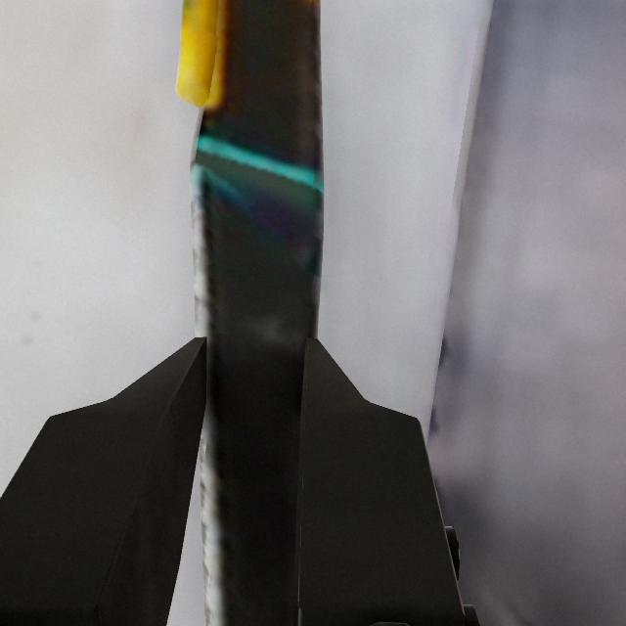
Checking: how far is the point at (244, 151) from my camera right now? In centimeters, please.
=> 11.1 cm.
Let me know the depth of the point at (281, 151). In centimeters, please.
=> 11.1 cm.
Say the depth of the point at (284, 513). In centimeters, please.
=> 10.5 cm.
